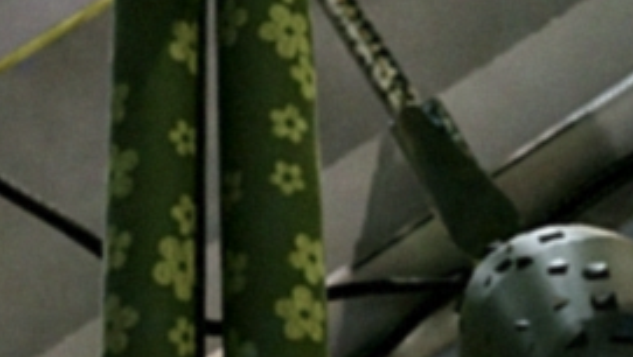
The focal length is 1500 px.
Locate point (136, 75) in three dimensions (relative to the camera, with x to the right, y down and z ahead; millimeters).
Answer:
(-14, -8, 116)

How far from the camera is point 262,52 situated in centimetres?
11.5

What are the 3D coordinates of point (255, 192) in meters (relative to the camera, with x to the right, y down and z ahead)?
(-0.005, 0.001, 0.111)

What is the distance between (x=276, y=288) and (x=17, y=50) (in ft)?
1.92

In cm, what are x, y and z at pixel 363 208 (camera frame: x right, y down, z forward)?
(2.3, 1.5, 74.5)

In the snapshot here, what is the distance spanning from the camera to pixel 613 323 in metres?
0.08

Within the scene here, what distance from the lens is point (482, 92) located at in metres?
0.76

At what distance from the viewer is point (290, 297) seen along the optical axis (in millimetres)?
108

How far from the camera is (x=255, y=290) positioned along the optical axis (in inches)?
4.27

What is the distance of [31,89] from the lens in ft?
2.33

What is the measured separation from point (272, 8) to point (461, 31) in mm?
649

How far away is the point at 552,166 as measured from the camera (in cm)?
74.7

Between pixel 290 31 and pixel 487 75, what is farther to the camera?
pixel 487 75

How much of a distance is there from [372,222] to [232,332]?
0.64m

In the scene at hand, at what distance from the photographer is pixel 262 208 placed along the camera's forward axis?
11.1 centimetres

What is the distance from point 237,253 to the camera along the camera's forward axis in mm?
110

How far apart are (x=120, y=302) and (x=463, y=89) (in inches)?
25.83

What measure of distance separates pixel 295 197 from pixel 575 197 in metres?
0.62
